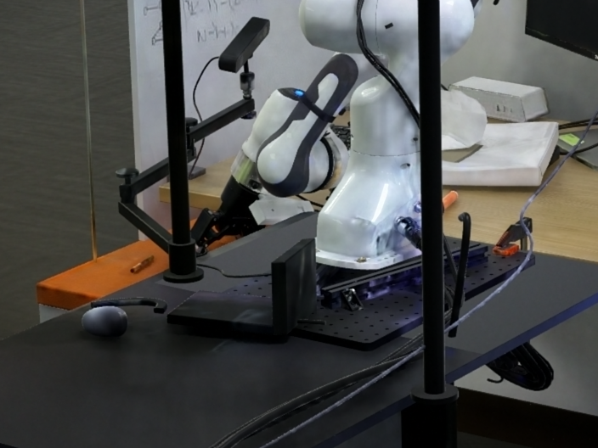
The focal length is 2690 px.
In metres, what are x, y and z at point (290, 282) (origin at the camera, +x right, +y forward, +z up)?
(-0.012, 3.700, -0.081)

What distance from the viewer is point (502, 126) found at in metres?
4.84

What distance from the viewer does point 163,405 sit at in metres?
3.50

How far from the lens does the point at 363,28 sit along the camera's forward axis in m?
3.84

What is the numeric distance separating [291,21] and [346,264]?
52.22 inches

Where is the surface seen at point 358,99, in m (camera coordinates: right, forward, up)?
(0.087, 3.887, 0.180)

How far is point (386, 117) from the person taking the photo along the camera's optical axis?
3.87m

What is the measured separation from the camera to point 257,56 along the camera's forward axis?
16.468 feet

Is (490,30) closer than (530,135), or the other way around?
(530,135)

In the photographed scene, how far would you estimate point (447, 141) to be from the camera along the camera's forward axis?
15.639 ft

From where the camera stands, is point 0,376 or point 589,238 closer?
point 0,376

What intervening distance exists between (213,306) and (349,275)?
25.8 cm

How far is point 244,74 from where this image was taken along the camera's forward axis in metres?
4.58

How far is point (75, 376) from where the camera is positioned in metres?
3.61

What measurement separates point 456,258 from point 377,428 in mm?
1124

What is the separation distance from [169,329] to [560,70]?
160.7 cm

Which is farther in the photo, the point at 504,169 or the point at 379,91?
the point at 504,169
